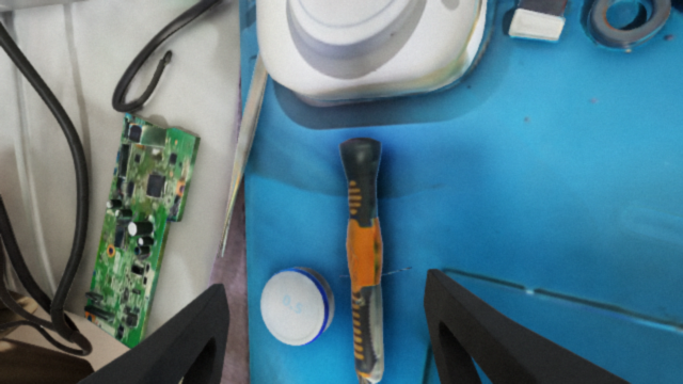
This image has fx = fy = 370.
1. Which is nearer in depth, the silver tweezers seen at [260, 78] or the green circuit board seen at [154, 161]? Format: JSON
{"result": "silver tweezers"}
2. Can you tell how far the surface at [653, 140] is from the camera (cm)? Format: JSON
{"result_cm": 12.5}
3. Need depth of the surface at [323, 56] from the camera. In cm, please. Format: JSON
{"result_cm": 14.9}
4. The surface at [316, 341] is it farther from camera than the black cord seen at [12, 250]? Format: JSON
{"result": false}
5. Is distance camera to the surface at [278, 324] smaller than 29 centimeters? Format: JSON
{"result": true}
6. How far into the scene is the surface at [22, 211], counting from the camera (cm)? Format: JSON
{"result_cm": 29.0}
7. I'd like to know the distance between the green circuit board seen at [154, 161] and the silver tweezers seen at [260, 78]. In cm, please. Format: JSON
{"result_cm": 9.2}
